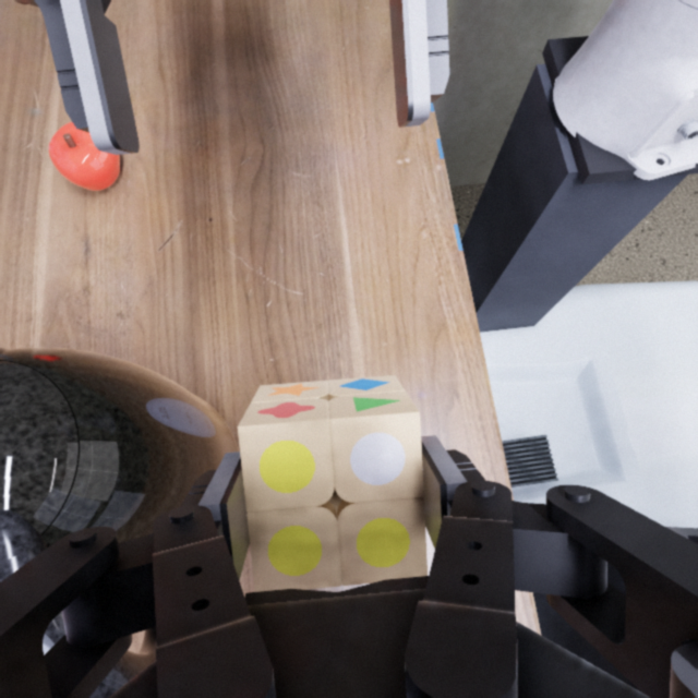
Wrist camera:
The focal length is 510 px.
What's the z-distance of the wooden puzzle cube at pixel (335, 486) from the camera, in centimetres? 14 centimetres
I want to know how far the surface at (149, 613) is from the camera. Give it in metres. 0.10 metres
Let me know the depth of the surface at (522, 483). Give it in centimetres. 87 centimetres
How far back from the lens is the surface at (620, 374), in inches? 37 inches
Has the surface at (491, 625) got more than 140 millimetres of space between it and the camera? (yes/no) No
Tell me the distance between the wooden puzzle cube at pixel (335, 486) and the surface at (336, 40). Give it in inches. 22 inches
